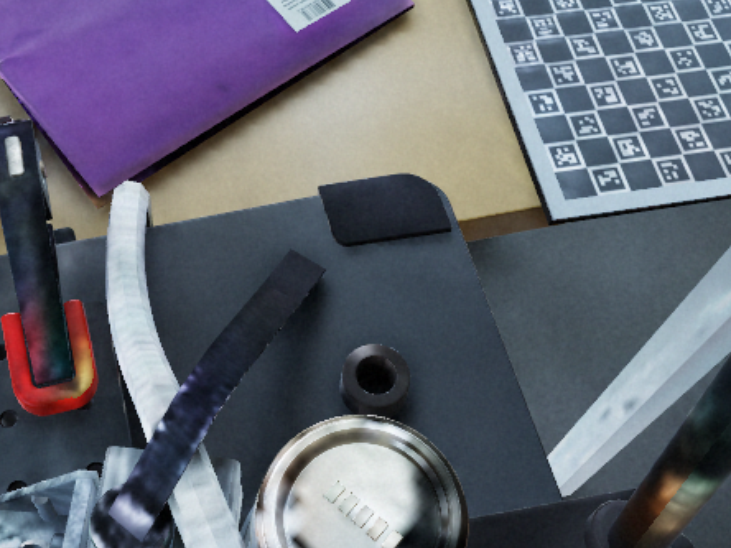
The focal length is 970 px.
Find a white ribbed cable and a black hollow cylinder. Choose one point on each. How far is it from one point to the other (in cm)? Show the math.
White ribbed cable: at (130, 331), depth ≈ 31.6 cm
Black hollow cylinder: at (400, 376), depth ≈ 34.6 cm
Offset in the image plane ≈ 9.2 cm
Depth offset = 34.6 − 31.6 = 3.0 cm
Total distance = √(offset in the image plane² + depth offset²) = √(9.2² + 3.0²) = 9.7 cm
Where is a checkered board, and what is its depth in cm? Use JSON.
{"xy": [647, 2], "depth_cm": 61.4}
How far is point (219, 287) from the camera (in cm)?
37.4
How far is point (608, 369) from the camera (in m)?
1.307
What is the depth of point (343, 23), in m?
0.588
